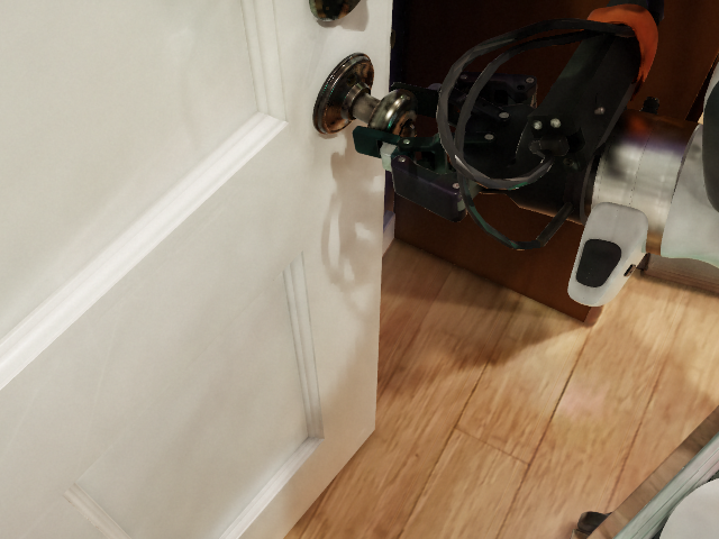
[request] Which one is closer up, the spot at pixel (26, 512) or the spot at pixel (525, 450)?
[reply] spot at pixel (26, 512)
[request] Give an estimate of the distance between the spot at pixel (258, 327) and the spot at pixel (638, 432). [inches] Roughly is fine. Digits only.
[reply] 35
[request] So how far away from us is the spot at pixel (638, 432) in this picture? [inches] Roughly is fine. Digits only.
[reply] 58
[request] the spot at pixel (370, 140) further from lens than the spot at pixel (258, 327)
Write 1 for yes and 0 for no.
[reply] 0
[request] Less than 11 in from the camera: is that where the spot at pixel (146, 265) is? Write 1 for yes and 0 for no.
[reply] 0
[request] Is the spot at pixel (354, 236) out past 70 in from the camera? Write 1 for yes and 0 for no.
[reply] 0
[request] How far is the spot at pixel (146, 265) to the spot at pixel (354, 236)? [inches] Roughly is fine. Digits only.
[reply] 13
